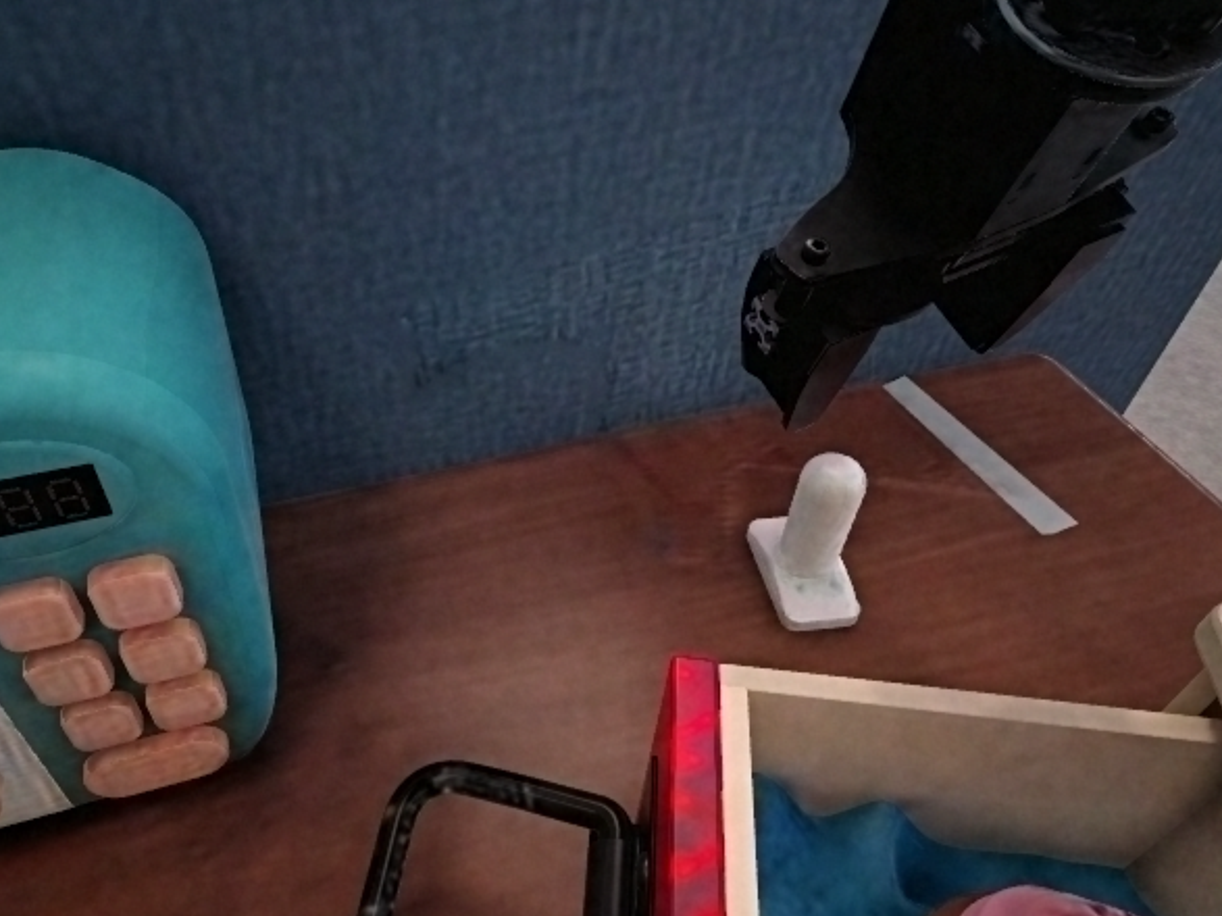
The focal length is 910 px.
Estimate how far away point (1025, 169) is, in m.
0.171
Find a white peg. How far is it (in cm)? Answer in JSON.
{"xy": [821, 500], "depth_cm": 27.9}
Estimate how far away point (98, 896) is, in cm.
24.4
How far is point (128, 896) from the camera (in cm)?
24.4
